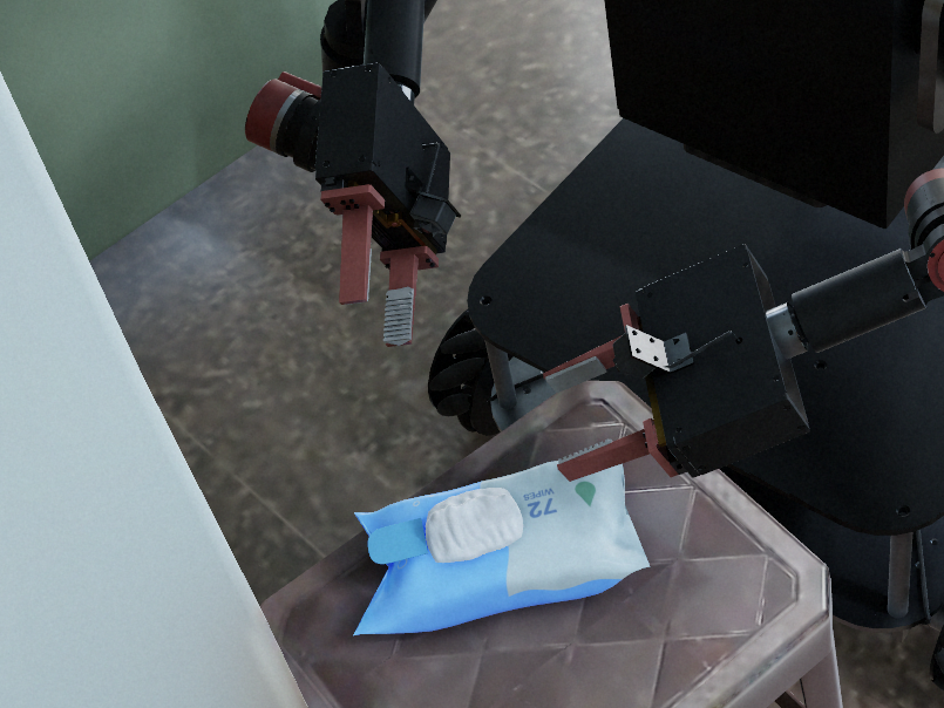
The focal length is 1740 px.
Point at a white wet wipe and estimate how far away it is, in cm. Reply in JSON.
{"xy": [474, 516], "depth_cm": 126.5}
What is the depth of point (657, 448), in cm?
115.2
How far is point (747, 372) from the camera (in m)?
1.153
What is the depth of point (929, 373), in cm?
168.1
